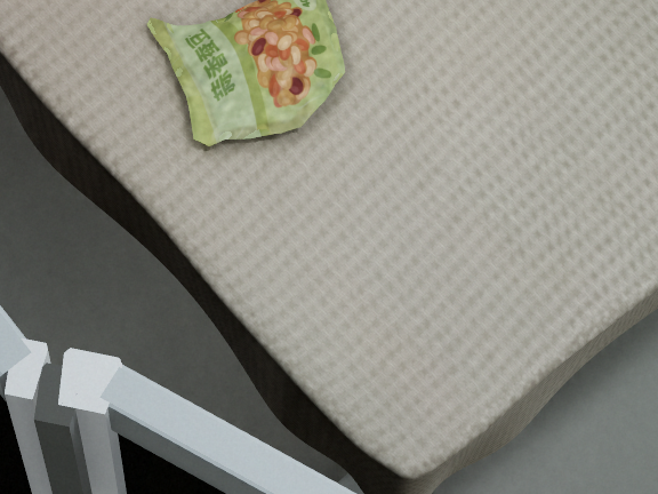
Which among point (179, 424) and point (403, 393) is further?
point (403, 393)

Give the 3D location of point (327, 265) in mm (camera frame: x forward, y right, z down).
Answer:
(2040, -1, 12)

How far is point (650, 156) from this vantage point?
6.783ft

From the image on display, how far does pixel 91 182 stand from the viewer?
2150 millimetres

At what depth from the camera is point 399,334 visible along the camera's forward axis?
202.8cm

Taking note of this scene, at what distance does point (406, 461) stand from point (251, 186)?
203mm

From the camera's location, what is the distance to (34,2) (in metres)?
2.087

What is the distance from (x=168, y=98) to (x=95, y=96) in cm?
4.7

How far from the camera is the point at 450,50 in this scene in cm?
208.5

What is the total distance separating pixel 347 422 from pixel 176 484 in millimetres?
970

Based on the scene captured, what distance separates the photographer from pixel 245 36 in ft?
6.769

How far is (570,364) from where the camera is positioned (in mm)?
2072

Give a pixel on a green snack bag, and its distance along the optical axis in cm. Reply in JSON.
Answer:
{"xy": [285, 64], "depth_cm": 205.7}

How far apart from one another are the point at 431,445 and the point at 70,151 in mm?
320

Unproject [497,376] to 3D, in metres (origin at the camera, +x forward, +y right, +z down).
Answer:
(2.022, 0.106, 0.081)

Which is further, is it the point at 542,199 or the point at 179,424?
the point at 542,199

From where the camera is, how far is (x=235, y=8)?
2.090m
